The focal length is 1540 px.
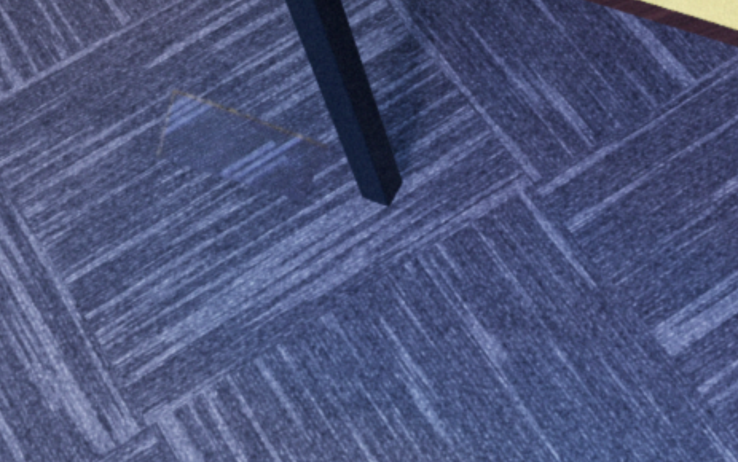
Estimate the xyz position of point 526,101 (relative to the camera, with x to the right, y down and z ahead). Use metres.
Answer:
(0.222, -0.183, 2.155)

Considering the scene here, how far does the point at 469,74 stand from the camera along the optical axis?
2195mm

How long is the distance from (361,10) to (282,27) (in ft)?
0.39

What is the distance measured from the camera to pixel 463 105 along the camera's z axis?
2.17 m

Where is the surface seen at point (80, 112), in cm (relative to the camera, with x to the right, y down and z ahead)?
(-41.6, -17.2, 228.9)

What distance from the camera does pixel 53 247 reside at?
2185 mm

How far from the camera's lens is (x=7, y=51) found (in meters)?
2.37

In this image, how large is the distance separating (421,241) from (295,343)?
8.54 inches

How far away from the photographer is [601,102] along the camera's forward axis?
2.13 metres

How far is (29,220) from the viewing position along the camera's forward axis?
2.21 metres

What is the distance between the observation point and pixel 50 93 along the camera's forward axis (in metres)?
2.32

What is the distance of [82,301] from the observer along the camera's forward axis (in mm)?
2134

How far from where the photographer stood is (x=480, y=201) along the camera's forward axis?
2091 mm

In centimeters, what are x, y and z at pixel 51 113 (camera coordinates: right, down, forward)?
(-45.8, -17.0, 229.7)

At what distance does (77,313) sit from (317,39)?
22.89 inches
